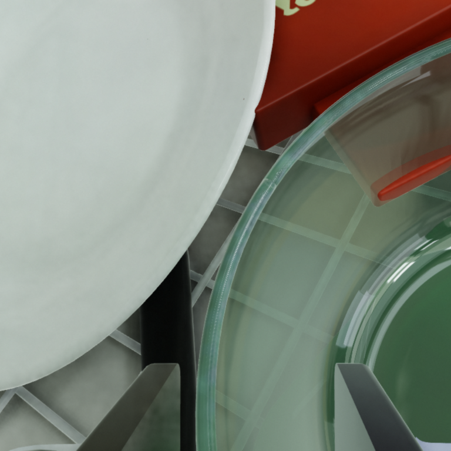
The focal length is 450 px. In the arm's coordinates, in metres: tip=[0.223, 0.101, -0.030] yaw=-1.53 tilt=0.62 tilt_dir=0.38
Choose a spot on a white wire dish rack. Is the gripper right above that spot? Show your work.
White wire dish rack: pixel (40, 408)
Where the gripper would land: (298, 445)
Offset right in the picture ≈ -0.097 m
Offset up in the picture ≈ 0.016 m
Picture right, in the arm's axes = (cos(yaw), sin(yaw)) = (cos(-1.53), sin(-1.53)) = (0.041, -0.999)
Picture up, in the arm's axes = (-sin(yaw), cos(yaw)) = (0.999, 0.041)
Move = offset right × picture right + offset up × picture up = -0.097 × (0.041, -0.999) + 0.016 × (0.999, 0.041) = (0.012, 0.098) m
New position = tip + move = (0.223, 0.101) + (0.012, 0.098) = (0.235, 0.199) m
Length of the move = √(0.012² + 0.098²) = 0.099 m
Lined up (within 0.02 m)? 0.099 ≥ 0.02, so no
